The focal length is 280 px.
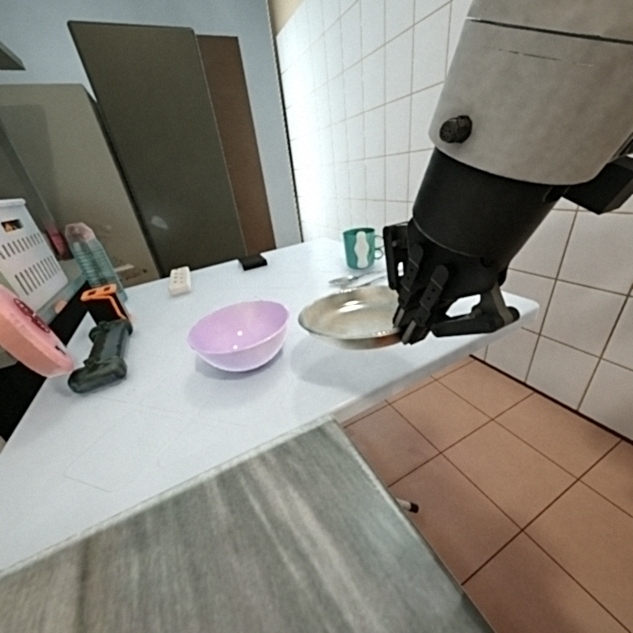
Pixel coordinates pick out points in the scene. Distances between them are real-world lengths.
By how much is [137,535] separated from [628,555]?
121.2 centimetres

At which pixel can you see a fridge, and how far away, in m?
(126, 82), 0.951 m

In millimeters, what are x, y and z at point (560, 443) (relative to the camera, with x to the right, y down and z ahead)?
(922, 480, 1050)

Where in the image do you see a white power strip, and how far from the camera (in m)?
(177, 277), 0.824 m

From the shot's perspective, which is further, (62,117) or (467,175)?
(62,117)

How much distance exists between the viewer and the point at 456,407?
1255mm

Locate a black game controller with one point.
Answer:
(100, 362)

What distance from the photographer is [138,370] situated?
0.47 meters

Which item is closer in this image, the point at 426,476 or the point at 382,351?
the point at 382,351

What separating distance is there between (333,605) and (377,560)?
4.1 cm

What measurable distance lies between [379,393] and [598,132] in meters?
0.31

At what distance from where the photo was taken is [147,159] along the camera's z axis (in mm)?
1052

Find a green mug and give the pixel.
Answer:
(354, 246)

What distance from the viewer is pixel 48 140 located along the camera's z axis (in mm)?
934

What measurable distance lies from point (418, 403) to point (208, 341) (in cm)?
113.5

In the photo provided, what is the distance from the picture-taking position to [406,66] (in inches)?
53.67

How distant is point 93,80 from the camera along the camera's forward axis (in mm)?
915

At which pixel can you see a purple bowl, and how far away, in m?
(263,335), 0.480 m

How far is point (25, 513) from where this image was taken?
27.5cm

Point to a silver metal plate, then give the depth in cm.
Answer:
(363, 310), 40.8 cm

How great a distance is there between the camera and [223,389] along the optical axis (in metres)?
0.40

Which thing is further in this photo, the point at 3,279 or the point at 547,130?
the point at 3,279

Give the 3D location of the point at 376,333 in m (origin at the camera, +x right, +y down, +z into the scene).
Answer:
(0.058, 0.016, 0.270)
